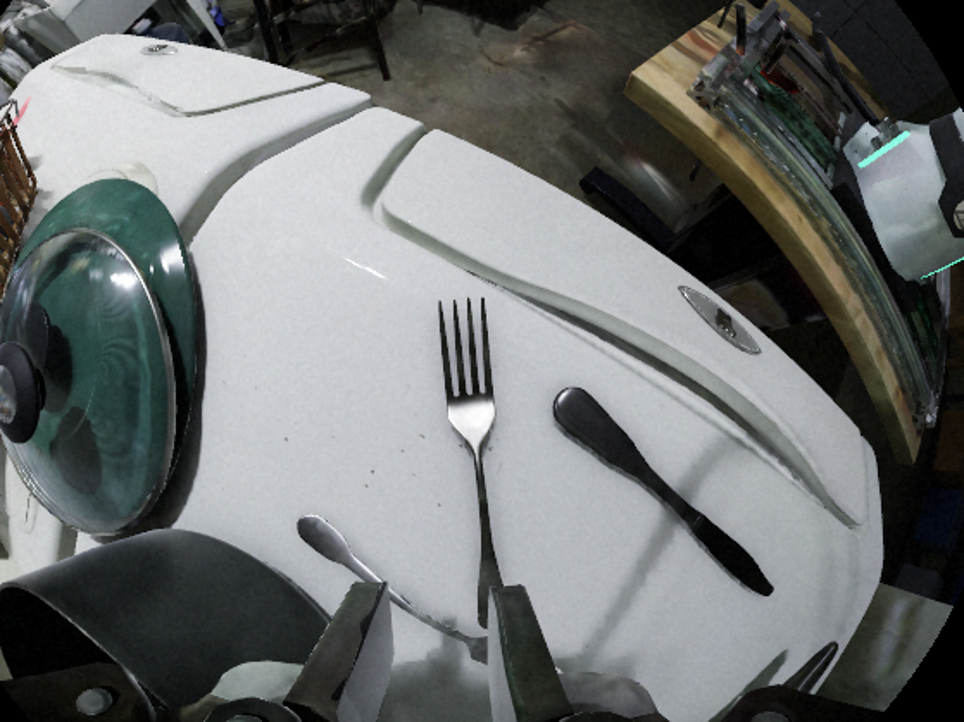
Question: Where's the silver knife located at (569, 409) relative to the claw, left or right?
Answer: right

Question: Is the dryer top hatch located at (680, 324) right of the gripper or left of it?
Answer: right

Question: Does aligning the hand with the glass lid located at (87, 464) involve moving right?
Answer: no

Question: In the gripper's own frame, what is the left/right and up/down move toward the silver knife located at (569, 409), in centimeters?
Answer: right: 6 cm and up: 3 cm

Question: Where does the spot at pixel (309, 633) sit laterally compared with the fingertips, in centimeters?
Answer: left: 6 cm

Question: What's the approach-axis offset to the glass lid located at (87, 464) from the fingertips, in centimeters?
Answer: roughly 7 cm

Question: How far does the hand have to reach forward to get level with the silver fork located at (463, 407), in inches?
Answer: roughly 4 in

